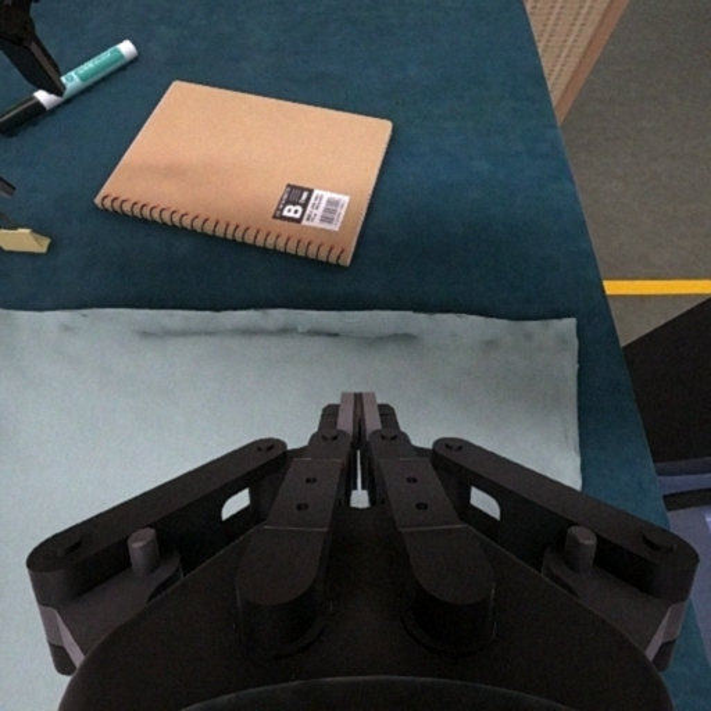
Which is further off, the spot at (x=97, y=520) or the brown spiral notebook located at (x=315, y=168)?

the brown spiral notebook located at (x=315, y=168)

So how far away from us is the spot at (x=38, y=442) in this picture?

247 millimetres

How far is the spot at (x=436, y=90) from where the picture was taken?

367 millimetres

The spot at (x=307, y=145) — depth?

330 millimetres

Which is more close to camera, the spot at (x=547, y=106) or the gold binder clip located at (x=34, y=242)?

the gold binder clip located at (x=34, y=242)

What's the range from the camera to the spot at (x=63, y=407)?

252 millimetres

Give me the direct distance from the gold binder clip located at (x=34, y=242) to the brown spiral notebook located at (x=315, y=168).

224 millimetres

